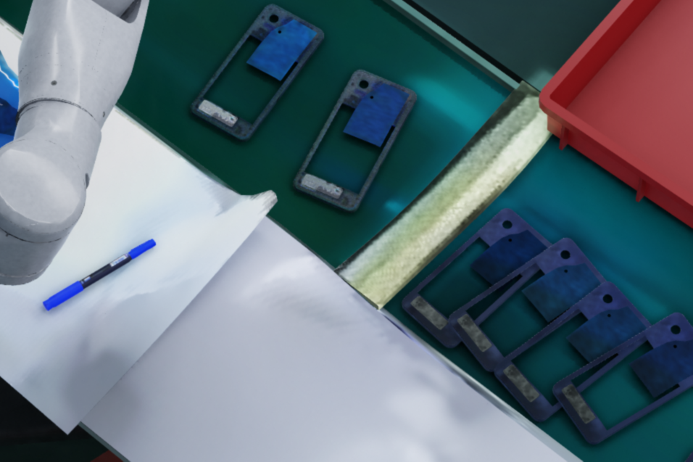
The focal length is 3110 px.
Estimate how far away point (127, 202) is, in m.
3.36
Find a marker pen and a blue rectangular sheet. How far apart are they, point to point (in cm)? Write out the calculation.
Marker pen: at (107, 270), depth ≈ 330.9 cm
Blue rectangular sheet: at (382, 112), depth ≈ 342.0 cm
Gap in the image plane ≈ 34.2 cm
Depth gap = 342.0 - 330.9 = 11.1 cm
Total distance = √(gap in the image plane² + depth gap²) = √(34.2² + 11.1²) = 36.0 cm
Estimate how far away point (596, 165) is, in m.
3.39
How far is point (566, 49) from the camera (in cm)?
344.1
